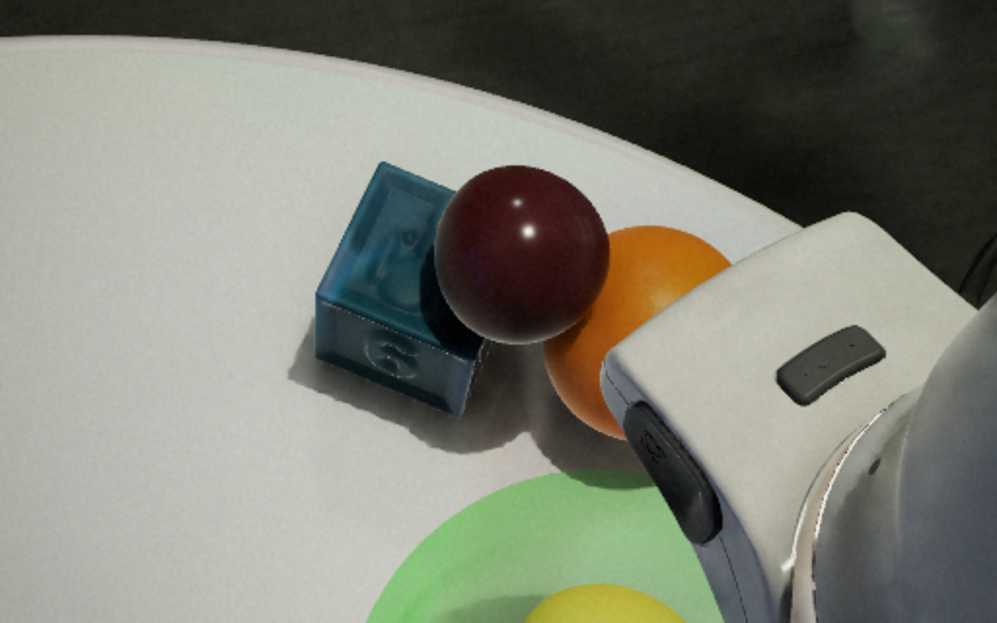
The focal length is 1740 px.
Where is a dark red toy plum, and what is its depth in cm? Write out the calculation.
Pixel: (495, 256)
Edges: (521, 165), (521, 344)
Size in the image = 344 - 165 = 179 px
Physical size ≈ 5.4 cm
Distance from the camera = focal length * physical size / size in the image = 1740 * 5.4 / 179 = 52.5 cm
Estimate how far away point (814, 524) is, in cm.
29.6
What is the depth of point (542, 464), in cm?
59.3
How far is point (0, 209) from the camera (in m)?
0.605
